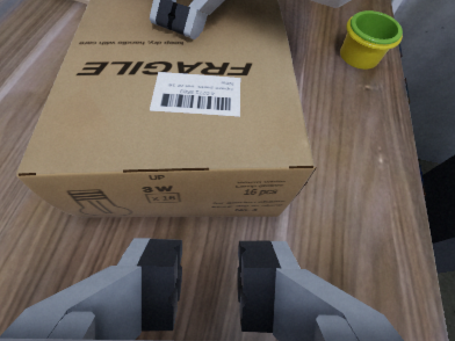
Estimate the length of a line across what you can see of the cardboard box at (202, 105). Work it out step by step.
Actual span ≈ 14.7 cm
Endpoints: (44, 105), (301, 105)
Span in pixels = 301 - 44 = 257 px
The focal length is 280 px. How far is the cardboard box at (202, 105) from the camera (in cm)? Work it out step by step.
Distance from the camera = focal length * actual span / span in pixels = 280 * 14.7 / 257 = 16.0 cm
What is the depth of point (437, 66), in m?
0.847
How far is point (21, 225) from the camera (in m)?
0.205
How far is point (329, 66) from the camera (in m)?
0.304
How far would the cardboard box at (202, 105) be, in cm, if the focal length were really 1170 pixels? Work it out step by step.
Distance from the camera = focal length * actual span / span in pixels = 1170 * 14.7 / 257 = 66.9 cm
